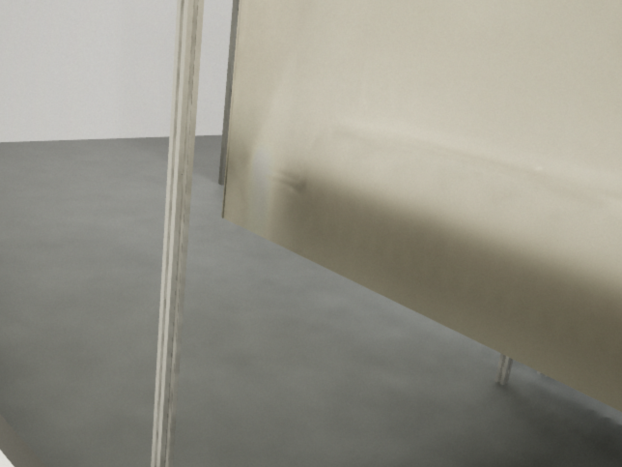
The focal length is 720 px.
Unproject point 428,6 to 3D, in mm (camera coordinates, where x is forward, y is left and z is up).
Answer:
(862, -140, 271)

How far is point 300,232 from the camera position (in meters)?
1.085

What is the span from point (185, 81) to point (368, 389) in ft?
3.836

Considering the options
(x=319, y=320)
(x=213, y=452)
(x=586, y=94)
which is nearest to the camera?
(x=586, y=94)

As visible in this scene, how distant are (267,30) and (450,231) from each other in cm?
43.9

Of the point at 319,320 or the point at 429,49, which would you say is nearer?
the point at 429,49

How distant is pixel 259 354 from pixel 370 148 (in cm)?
128.7

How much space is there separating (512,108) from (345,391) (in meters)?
1.327

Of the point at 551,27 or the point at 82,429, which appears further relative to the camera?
the point at 82,429

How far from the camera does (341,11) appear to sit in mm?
970

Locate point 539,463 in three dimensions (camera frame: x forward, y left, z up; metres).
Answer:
(1.750, -0.562, -0.566)

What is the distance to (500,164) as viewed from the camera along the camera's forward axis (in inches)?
31.98

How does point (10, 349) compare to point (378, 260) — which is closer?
point (378, 260)

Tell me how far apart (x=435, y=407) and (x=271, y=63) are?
1200 mm

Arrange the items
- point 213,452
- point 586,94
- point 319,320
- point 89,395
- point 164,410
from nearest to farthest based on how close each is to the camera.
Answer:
point 586,94, point 164,410, point 213,452, point 89,395, point 319,320

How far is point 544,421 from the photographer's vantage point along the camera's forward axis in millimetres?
1951

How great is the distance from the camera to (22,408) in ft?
5.660

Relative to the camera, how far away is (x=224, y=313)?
2.383 metres

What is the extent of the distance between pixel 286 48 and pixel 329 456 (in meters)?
1.009

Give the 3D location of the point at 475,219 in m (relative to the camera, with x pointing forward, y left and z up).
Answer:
(0.846, -0.194, 0.016)

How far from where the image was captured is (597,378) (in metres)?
0.753

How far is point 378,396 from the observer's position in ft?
6.473

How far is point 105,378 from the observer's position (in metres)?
1.901
